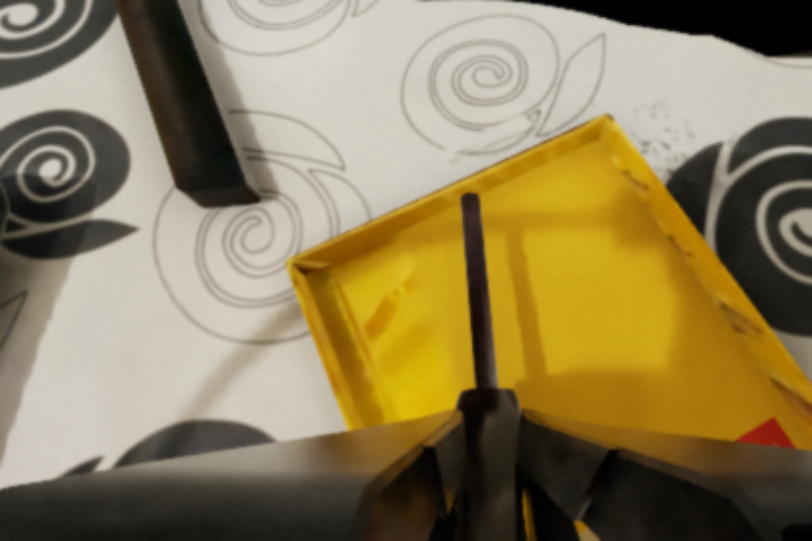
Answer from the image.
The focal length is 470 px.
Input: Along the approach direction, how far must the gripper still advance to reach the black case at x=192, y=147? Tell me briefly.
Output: Estimated 52 mm.
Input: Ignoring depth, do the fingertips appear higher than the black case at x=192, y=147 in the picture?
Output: No.
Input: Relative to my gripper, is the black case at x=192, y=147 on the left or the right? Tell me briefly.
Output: Left for the black case at x=192, y=147.
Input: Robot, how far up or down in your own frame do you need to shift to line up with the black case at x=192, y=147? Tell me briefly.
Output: Go 65 mm up.
